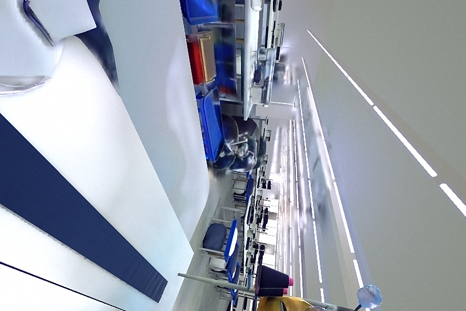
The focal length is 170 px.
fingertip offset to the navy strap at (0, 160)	276 millimeters to the left, then 37 millimeters up, then 115 millimeters forward
